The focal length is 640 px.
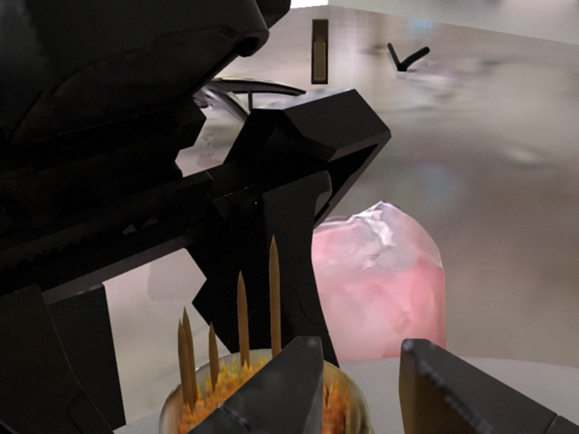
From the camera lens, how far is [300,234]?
0.17 meters

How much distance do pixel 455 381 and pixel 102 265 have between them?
10.4 centimetres

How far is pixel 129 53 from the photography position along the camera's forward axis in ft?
0.35

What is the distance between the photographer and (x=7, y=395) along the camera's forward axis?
0.12 metres

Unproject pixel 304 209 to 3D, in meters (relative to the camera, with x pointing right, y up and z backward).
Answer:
(0.004, 0.002, -0.175)

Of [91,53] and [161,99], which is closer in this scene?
[91,53]

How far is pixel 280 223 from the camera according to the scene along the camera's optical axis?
16.9 cm

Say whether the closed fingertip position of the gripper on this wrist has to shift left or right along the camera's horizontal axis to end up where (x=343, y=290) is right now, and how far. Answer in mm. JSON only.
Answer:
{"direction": "right", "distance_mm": 29}

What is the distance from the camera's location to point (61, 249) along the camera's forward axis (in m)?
0.16

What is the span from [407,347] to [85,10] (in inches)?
2.99

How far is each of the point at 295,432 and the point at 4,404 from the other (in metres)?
0.08

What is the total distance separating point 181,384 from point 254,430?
82 millimetres

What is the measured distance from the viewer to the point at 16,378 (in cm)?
12.4

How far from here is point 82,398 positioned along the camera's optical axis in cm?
13.2

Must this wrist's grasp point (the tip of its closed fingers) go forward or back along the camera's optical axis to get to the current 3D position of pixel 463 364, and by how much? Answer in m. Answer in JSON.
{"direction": "back", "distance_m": 0.017}

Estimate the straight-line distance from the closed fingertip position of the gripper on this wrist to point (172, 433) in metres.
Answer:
0.05

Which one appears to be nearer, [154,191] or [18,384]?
[18,384]

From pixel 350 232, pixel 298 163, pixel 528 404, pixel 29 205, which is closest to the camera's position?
pixel 528 404

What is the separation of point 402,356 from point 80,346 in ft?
0.85

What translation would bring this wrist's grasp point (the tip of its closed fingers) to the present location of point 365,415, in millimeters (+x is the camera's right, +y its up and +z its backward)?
(4, -16, -27)

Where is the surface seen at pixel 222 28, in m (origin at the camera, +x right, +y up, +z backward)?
(-0.013, 0.036, -0.122)

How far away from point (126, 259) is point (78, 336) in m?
0.18

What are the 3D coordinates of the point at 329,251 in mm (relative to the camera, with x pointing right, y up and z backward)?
(33, -28, -529)

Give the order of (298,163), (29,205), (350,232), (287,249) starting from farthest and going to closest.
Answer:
(350,232), (298,163), (287,249), (29,205)

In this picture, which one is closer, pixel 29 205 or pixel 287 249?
pixel 29 205

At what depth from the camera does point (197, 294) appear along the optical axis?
0.20 metres

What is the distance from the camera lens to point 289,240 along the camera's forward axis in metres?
0.17
